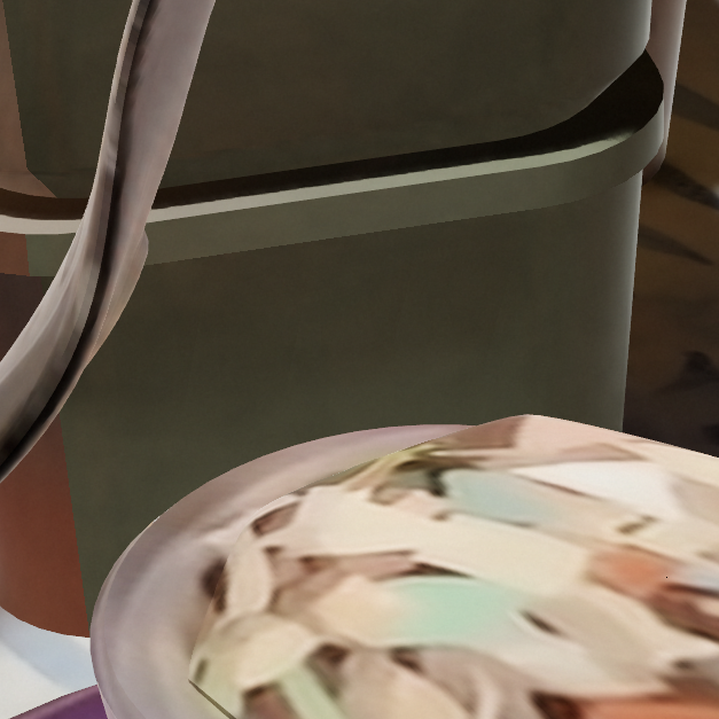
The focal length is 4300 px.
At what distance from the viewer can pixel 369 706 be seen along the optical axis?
20.04 inches

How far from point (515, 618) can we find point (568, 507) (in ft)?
0.086

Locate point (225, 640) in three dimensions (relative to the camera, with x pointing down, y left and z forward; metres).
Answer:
(0.034, 0.016, 0.524)

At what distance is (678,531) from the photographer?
539 millimetres

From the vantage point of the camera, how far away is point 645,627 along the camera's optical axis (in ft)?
1.705

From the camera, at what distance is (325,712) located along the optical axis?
0.510m

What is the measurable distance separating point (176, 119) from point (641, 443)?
169 mm

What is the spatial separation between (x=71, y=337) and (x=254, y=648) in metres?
0.150

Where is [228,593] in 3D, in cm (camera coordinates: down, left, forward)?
(2.9, 1.6, 53.3)

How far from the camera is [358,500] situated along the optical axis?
21.50 inches

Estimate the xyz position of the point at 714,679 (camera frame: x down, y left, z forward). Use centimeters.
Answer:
(3.8, -4.2, 51.3)

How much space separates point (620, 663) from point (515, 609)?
0.053ft

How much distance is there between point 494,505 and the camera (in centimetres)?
54.3

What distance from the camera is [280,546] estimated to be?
1.768 feet

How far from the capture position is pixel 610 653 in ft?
1.690

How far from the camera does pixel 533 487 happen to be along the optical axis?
1.793ft
